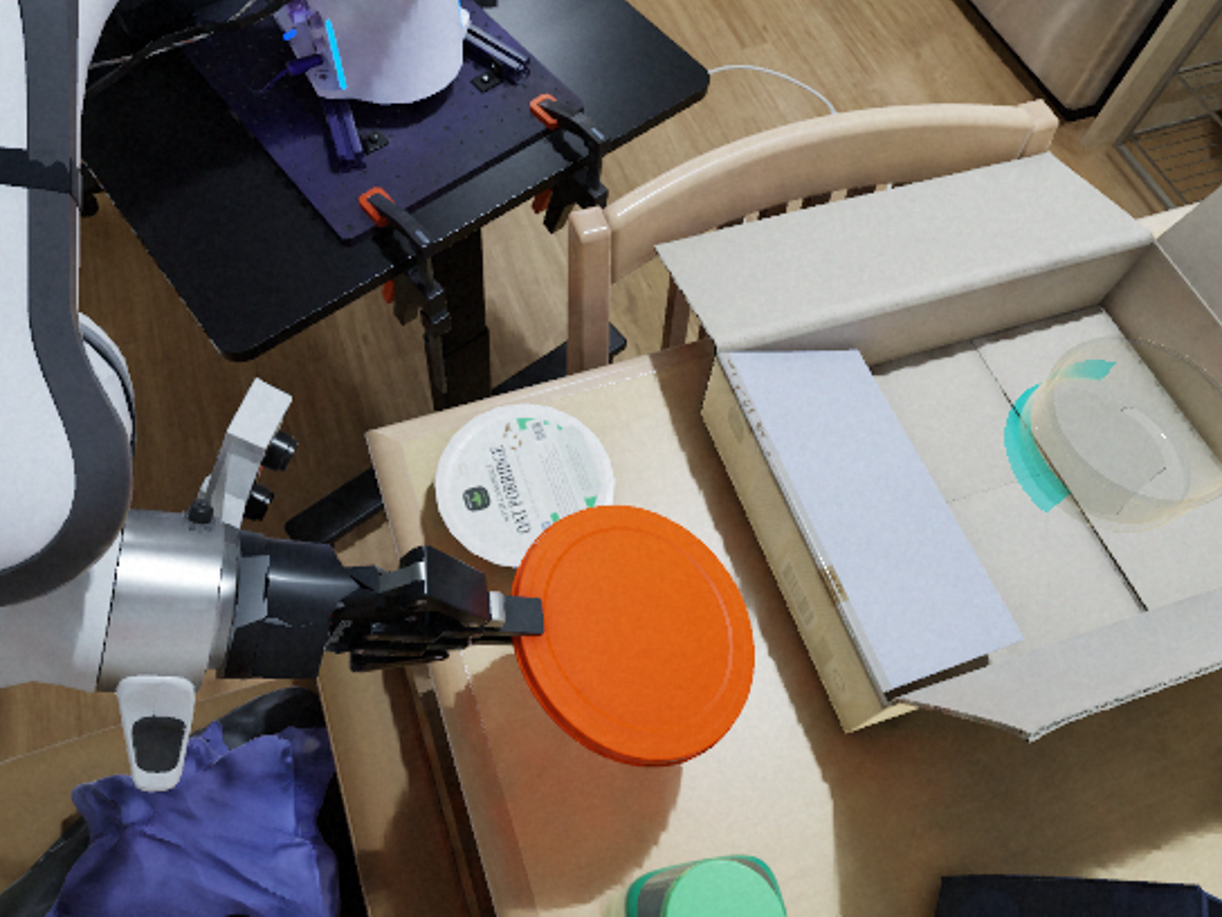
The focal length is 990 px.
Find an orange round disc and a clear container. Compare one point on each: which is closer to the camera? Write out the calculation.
Orange round disc: at (668, 598), depth ≈ 60.9 cm
Clear container: at (1140, 464), depth ≈ 81.0 cm
Compare the depths: 60.9 < 81.0
Closer: orange round disc
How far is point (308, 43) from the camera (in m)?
1.030
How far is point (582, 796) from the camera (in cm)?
68.2
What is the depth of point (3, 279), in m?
0.339
